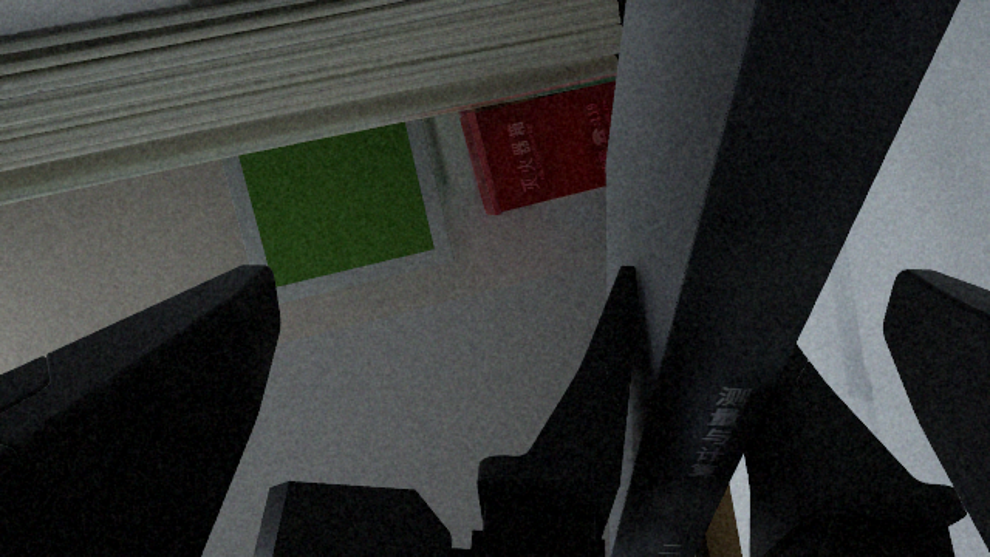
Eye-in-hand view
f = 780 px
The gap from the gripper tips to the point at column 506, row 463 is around 0.058 meters.
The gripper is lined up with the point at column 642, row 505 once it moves 0.026 meters right and 0.097 meters down.
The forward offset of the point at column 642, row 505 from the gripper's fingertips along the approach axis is 0.060 meters.
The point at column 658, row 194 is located 0.075 meters from the end effector's fingertips.
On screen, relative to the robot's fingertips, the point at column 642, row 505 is lower.
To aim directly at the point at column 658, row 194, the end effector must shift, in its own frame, down.
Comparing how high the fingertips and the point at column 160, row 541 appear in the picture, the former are higher.
